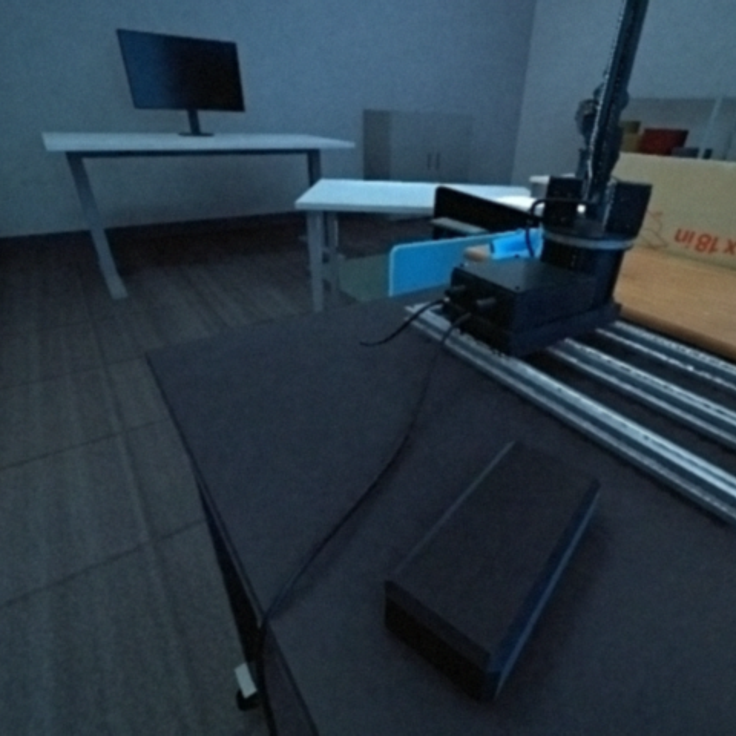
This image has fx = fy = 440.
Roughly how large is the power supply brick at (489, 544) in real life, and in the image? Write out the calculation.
True size ≈ 13.5 cm
Edges: (428, 662), (538, 450)
Size in pixels = √((538 - 428)² + (662 - 450)²) = 239 px
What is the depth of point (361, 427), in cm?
35.7
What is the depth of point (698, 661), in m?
0.212
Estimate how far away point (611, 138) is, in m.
0.426
